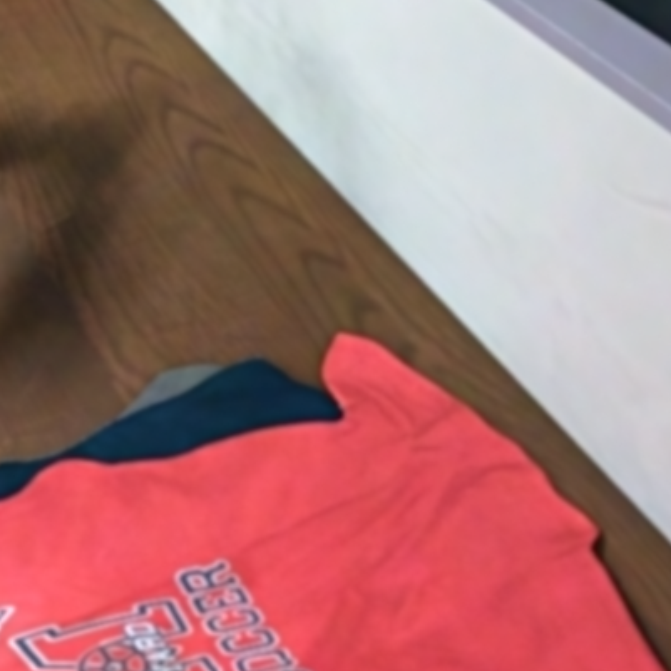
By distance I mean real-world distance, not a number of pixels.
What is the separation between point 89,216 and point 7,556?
44.3 cm

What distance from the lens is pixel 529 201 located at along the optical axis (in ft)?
2.714

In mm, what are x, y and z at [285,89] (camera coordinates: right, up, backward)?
(-63, 308, -1149)

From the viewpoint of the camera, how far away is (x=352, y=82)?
100.5 cm

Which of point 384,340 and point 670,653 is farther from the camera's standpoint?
point 384,340

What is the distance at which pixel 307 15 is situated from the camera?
1.031 metres

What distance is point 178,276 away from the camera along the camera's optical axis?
1.025 meters

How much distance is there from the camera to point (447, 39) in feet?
2.733

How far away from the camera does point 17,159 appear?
1.137 meters

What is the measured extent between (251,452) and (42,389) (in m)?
0.228

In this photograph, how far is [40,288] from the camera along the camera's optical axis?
3.287 feet

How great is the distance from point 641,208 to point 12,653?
58.4 cm

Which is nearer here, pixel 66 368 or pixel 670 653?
pixel 670 653

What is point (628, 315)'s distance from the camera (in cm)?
77.8

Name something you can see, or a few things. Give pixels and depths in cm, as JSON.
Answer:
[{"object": "red shirt", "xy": [340, 591], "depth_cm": 76.9}, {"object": "dark blue cloth", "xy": [168, 434], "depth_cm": 86.7}, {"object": "grey cloth", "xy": [181, 384], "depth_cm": 92.1}]

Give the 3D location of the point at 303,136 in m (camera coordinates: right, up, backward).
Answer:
(-0.040, 0.250, -1.157)

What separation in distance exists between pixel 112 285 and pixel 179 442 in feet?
0.779
